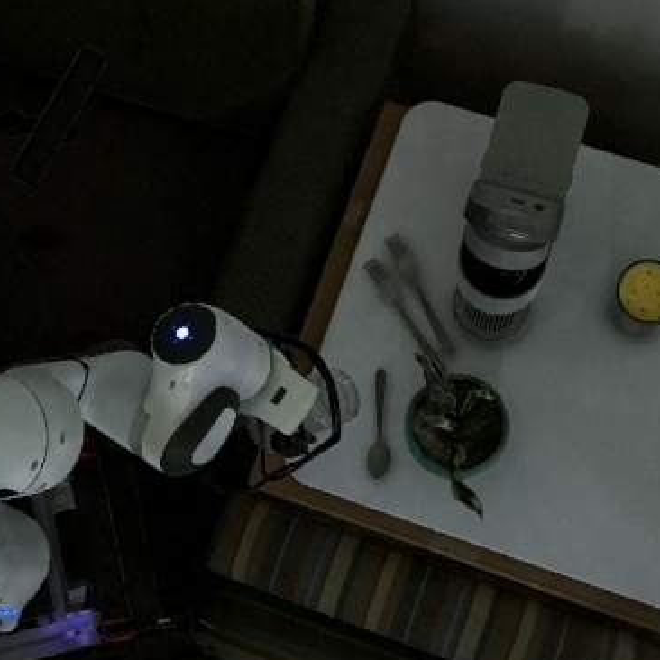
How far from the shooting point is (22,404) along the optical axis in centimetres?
109.0

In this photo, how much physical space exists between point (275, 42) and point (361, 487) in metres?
0.682

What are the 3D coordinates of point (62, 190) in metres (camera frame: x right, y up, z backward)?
(-0.453, 0.237, -2.149)

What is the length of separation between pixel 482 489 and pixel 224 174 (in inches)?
28.59

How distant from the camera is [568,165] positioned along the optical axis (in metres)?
1.550

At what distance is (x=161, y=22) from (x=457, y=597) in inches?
37.84

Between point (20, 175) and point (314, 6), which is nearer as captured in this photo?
point (20, 175)

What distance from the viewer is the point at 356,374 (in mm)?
1813

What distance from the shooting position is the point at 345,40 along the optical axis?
77.57 inches

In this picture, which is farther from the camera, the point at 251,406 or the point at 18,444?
the point at 251,406

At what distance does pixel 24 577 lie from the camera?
162.3 cm

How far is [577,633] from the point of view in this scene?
1.757m

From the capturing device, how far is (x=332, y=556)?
1.811 m

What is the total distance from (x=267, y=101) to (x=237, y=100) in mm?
50

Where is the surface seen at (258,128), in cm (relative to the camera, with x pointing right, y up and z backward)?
(-11.8, 33.2, -209.4)

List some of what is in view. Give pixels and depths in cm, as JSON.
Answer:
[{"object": "gray coffee maker", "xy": [502, 210], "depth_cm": 150.7}, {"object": "silver spoon", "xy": [379, 458], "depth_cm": 178.1}, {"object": "dark cylindrical container", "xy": [651, 294], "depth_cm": 171.0}, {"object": "green plant", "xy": [455, 446], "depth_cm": 163.3}, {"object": "silver fork", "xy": [410, 271], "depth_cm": 182.3}]

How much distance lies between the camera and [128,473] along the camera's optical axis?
69.14 inches

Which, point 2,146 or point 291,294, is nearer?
point 291,294
